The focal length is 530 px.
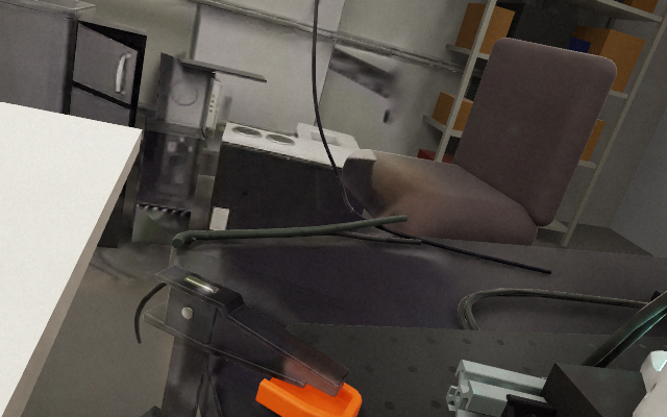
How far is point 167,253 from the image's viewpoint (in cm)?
193.6

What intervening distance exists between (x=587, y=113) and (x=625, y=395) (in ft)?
4.26

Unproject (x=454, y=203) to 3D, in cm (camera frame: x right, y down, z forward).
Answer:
(31.7, -1.2, 138.3)

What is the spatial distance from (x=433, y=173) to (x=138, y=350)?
97.0 cm

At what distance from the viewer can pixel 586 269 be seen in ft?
1.78

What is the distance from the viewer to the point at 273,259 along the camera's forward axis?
14.95 inches

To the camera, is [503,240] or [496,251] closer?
[496,251]

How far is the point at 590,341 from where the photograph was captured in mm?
360

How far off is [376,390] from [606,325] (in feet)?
0.86

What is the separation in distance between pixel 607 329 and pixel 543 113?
117.3 centimetres

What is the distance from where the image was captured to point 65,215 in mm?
368

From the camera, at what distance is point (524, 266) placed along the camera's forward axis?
49.0 cm

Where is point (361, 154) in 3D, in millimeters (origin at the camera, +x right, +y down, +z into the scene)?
(85, -166, 1634)

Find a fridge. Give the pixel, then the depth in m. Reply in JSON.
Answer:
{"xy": [97, 97], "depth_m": 1.642}

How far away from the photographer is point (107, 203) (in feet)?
1.36

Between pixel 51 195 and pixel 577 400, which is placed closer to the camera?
pixel 577 400

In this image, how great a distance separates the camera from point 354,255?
422 mm

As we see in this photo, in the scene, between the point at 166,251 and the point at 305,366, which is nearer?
the point at 305,366
